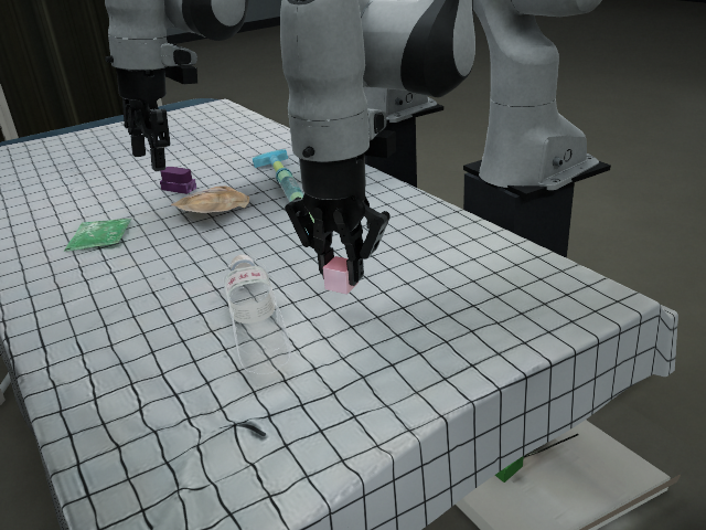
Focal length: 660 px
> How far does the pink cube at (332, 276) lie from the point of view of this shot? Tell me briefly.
823 millimetres from the camera.
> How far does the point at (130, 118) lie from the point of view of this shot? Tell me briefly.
1114 millimetres from the camera.
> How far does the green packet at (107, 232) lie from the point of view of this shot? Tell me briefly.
1100 millimetres from the camera.
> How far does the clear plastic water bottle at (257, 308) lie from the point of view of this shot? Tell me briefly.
773 millimetres from the camera.
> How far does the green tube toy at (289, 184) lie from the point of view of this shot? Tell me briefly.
1171 millimetres from the camera.
